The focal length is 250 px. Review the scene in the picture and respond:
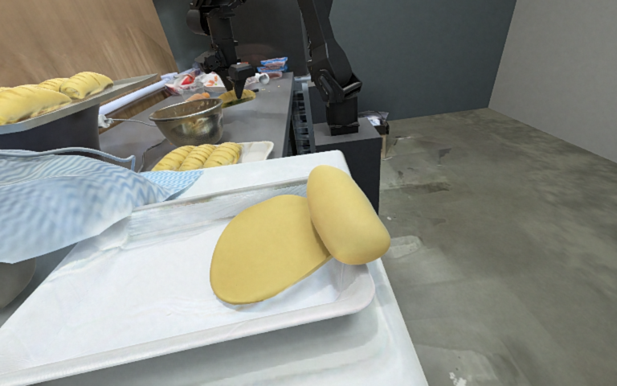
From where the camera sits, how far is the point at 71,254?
7.90 inches

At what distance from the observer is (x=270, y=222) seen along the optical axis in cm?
21.9

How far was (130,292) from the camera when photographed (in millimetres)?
191

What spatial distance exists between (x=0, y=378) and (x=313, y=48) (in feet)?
1.859

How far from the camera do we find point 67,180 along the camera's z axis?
219 mm

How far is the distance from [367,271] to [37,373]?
18.0 cm

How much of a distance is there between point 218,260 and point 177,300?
0.038 metres

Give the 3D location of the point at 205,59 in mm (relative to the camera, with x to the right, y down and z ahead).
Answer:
(-261, -337, 632)

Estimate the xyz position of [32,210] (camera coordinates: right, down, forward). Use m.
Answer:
(-0.211, 0.013, 0.191)

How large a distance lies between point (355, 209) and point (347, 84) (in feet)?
1.577

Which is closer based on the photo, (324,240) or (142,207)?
(324,240)

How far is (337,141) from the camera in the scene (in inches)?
21.14

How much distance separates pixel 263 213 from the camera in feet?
0.765

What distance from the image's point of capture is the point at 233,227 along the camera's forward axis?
0.760 ft

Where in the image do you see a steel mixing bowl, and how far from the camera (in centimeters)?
[204,116], 54.3 centimeters

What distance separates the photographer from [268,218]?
0.736 feet

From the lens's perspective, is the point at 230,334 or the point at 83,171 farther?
the point at 83,171

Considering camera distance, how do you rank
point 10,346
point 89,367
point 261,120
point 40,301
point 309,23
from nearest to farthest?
point 89,367, point 10,346, point 40,301, point 309,23, point 261,120
